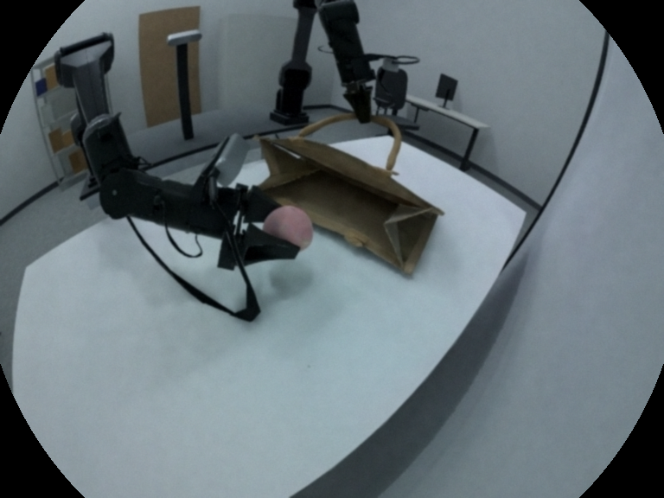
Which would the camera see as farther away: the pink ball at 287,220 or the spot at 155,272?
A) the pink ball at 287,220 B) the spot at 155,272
B

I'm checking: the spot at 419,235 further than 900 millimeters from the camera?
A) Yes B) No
B

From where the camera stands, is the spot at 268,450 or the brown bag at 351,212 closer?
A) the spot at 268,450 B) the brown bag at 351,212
A

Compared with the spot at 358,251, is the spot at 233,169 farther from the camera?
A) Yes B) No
B

